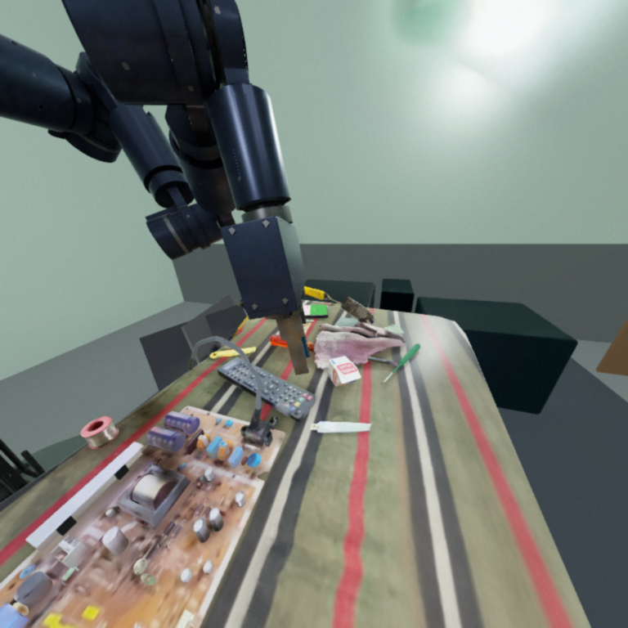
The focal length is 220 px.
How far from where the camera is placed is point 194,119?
0.214 metres

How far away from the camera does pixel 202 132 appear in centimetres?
23.0

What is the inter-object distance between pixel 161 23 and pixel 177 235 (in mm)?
279

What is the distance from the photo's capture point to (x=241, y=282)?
171mm

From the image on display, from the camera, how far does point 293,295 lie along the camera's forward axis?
0.174 m

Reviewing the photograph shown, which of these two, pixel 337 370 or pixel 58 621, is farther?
pixel 337 370

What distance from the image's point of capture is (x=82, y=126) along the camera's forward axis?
0.400m

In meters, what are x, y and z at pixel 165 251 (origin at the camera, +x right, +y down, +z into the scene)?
(-0.262, -0.111, 0.385)

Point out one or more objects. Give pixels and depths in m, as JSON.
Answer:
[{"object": "solder spool", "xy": [99, 435], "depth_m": 0.263}, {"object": "grey power cord", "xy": [225, 342], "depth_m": 0.272}, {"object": "pinkish purple rag", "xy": [356, 334], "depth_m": 0.447}, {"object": "grey remote control", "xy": [301, 399], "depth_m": 0.309}, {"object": "ribbed curved cylinder", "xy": [354, 306], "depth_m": 0.485}]

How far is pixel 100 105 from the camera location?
40.5cm

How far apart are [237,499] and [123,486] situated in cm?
12.8

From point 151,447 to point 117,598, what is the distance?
126mm

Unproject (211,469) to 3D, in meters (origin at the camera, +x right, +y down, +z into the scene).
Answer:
(-0.106, 0.161, 0.225)

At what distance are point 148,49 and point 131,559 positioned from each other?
0.385 metres

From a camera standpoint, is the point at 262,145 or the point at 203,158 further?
the point at 203,158

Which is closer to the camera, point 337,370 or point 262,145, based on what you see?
point 262,145

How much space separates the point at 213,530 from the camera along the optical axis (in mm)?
190

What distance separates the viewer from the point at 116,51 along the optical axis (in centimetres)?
14.8
